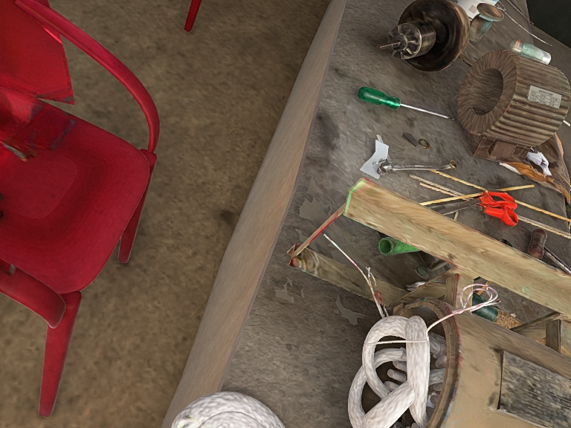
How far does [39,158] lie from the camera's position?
1167 millimetres

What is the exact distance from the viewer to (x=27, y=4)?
1.152 meters

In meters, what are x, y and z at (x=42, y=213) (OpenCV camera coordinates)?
(-0.462, -0.001, 1.091)

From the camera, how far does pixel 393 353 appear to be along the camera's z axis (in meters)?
0.704

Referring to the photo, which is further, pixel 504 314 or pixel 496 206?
pixel 496 206

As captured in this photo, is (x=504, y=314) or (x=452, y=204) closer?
(x=504, y=314)

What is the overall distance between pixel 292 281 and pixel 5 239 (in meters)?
0.554

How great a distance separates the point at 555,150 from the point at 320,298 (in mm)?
940

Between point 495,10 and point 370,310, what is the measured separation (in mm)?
853

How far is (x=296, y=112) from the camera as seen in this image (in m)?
1.773

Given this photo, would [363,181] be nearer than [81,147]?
Yes

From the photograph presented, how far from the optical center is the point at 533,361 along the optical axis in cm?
61.5

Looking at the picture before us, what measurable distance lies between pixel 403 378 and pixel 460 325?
0.138 meters

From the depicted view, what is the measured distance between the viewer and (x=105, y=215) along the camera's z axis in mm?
1153

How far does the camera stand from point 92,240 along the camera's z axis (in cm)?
110.3

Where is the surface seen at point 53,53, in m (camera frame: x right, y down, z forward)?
(-0.505, -0.351, 1.254)

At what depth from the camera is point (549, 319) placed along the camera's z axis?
704 mm

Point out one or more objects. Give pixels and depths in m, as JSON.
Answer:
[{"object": "crumpled white paper", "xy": [538, 158], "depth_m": 1.302}, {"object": "red chair", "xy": [48, 222], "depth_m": 1.085}, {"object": "red-handled scissors", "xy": [503, 217], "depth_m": 1.146}, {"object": "green-handled screwdriver", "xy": [373, 95], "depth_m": 1.201}, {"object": "ribbed brown motor", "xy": [511, 122], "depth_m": 1.206}, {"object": "motor rotor", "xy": [421, 27], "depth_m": 1.267}]
